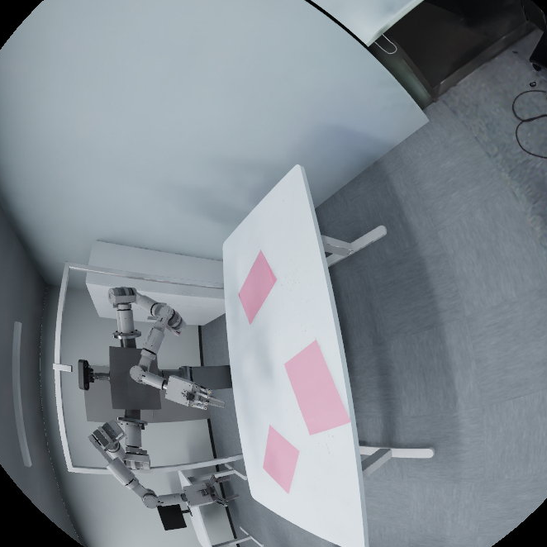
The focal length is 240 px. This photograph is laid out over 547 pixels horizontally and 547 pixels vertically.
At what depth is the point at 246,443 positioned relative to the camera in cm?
108.9

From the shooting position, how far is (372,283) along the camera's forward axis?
1497 mm

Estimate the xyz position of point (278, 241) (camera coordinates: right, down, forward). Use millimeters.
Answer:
(19, -136, 1035)

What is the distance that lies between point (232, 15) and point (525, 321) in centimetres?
188.6

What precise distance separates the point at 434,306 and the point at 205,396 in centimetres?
119.6

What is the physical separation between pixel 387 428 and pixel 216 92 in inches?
85.01

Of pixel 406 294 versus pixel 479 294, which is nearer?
pixel 479 294

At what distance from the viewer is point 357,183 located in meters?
1.66

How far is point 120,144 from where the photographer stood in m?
1.12

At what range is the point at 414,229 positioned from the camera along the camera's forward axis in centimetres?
126.6

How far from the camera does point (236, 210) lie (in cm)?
194.0

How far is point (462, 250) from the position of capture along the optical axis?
100.8cm

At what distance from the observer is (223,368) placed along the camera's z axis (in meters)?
1.32

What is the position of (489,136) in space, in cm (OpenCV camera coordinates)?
(120.1, -74.4, 81.7)

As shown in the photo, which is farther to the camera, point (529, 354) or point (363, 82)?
point (363, 82)

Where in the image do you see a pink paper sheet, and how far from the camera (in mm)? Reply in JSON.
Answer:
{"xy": [249, 301], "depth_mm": 1177}

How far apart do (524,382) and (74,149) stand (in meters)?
2.79
